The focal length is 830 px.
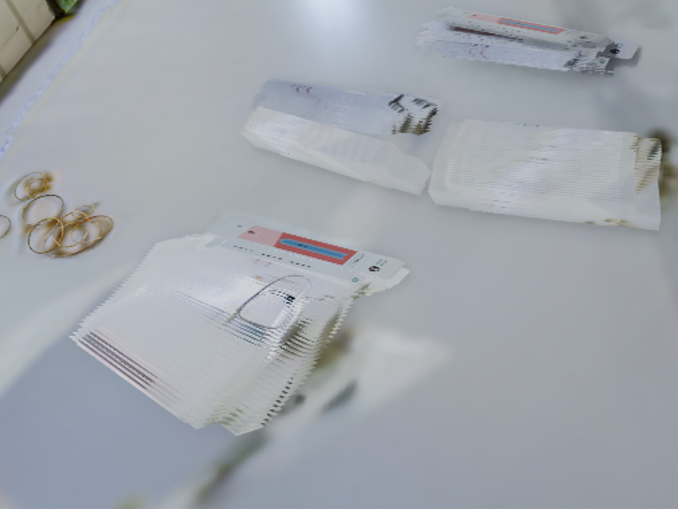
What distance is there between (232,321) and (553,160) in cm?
37.3

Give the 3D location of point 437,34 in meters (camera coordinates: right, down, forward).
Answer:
(0.131, -0.294, 1.102)

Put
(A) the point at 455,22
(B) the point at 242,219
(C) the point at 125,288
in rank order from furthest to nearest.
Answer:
(A) the point at 455,22 > (B) the point at 242,219 > (C) the point at 125,288

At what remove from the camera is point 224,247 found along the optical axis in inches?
36.60

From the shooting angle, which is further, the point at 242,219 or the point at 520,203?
the point at 242,219

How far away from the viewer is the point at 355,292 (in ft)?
2.76

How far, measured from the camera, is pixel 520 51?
1.04 meters

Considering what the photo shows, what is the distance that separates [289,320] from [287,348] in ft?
0.09

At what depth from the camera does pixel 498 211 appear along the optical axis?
91.6 centimetres

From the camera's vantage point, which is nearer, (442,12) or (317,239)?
(317,239)

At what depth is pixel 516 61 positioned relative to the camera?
1020 millimetres

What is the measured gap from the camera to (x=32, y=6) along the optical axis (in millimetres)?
1327

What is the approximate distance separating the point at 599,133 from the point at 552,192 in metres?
0.11

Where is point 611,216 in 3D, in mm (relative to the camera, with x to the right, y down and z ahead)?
(283, -39, 851)

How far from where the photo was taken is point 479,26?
1.10 meters

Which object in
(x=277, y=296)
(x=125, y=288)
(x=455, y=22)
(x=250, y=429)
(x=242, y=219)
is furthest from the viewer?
(x=455, y=22)

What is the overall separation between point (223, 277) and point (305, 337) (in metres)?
0.12

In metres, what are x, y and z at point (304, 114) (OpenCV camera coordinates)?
(-0.043, -0.174, 1.032)

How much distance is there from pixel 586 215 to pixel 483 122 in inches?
6.36

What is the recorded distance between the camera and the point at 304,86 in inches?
43.13

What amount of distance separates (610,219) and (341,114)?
0.35m

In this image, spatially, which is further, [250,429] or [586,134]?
[586,134]

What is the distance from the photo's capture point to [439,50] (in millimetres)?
1067
